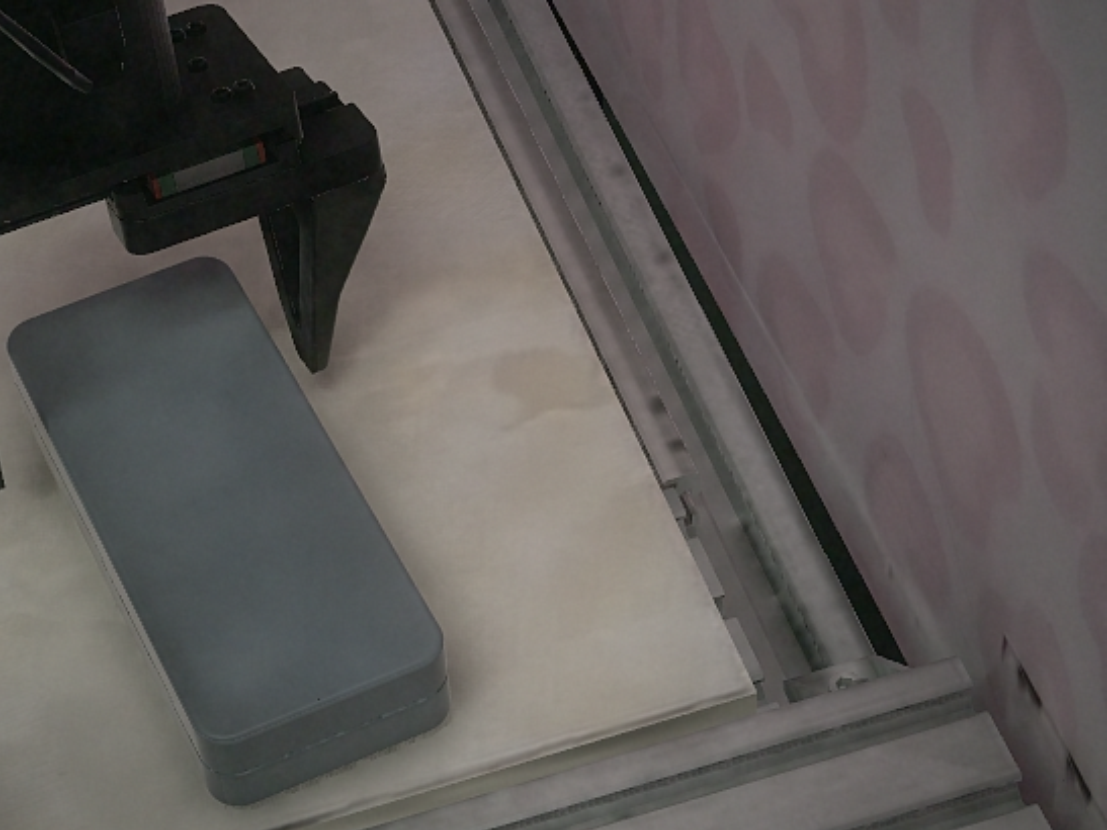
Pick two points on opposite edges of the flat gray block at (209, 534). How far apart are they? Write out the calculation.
Real size ≈ 7.1 cm
Endpoints: (107, 584), (346, 467)
Size in pixels = sqrt((346 - 107)^2 + (584 - 467)^2) = 266 px
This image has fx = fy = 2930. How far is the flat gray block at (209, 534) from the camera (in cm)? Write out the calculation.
Depth = focal length * real size / size in pixels = 2930 * 7.1 / 266 = 78.2 cm
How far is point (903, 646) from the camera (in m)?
0.858
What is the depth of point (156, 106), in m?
0.744
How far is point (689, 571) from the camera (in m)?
0.790
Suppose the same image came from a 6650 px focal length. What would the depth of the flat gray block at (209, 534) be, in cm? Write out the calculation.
Depth = focal length * real size / size in pixels = 6650 * 7.1 / 266 = 177.5 cm
